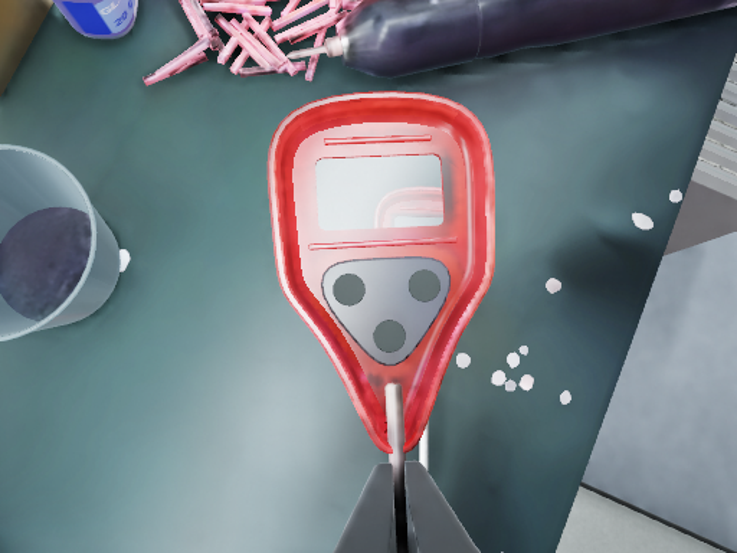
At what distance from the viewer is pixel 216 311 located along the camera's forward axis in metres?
0.23

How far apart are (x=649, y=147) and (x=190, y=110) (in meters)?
0.20

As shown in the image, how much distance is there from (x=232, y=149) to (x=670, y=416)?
3.229 feet

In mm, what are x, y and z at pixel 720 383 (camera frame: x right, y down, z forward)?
(608, 185, 1004)

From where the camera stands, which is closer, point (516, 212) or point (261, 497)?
point (261, 497)

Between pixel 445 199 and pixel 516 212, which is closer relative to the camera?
pixel 445 199

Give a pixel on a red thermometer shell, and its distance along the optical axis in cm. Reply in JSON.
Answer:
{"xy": [353, 185], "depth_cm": 11.9}

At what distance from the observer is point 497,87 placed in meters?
0.26

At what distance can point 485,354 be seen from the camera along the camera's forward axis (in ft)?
0.78

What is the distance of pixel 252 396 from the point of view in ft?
0.75

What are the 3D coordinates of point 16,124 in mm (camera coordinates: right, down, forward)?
(-146, -63, 241)

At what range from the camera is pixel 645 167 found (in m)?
0.25

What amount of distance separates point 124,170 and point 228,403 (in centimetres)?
10.5

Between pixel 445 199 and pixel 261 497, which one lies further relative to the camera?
pixel 261 497

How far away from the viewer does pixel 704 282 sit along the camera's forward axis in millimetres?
1031

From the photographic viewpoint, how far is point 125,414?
0.23 meters

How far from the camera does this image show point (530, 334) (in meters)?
0.24

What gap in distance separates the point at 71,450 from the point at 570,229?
0.22m
